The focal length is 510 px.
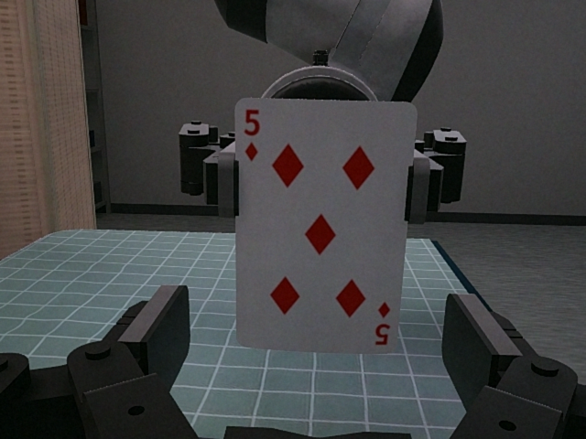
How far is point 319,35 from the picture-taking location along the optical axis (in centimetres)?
36.7

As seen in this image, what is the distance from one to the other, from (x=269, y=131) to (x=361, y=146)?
29mm

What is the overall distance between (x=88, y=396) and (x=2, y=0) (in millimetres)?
1061

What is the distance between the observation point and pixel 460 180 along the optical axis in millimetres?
205

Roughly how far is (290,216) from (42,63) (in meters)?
1.002

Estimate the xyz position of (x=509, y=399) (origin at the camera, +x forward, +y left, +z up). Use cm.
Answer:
(8.4, -3.5, -2.9)

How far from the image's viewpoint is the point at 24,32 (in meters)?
0.945

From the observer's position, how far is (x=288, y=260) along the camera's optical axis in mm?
168

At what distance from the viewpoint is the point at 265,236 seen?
0.546 ft

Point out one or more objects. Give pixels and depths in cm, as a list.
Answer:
- playing card (326,265): 16.7 cm

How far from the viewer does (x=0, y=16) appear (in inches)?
36.44

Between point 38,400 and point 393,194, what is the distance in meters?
0.111

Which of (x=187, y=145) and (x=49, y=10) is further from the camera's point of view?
(x=49, y=10)

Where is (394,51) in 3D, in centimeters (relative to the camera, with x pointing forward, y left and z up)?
(36.2, -7.2, 11.9)

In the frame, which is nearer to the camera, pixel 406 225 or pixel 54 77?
pixel 406 225

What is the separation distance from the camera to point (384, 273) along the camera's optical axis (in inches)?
6.62

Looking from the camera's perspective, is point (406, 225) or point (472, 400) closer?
point (472, 400)

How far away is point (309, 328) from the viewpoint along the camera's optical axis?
0.174 m
